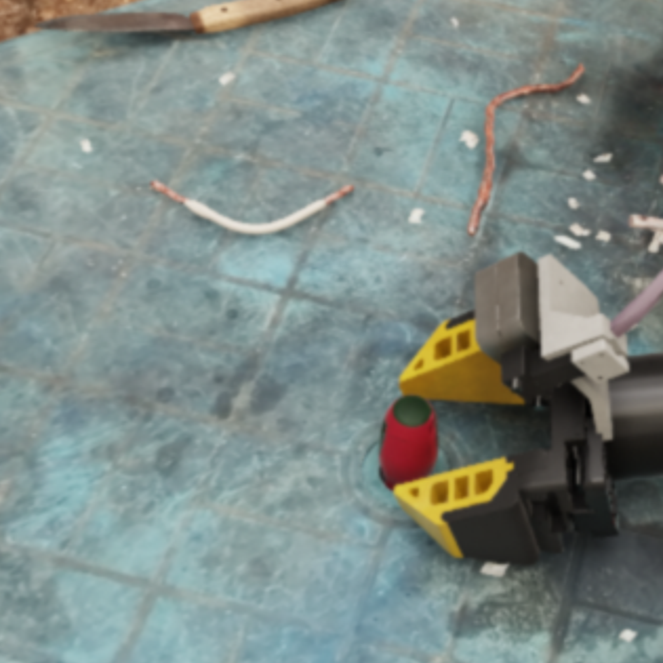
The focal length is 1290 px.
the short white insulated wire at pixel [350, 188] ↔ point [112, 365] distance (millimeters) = 172
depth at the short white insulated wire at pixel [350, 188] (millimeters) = 742
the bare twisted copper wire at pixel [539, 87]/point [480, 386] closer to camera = point [480, 386]
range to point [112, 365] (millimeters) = 673
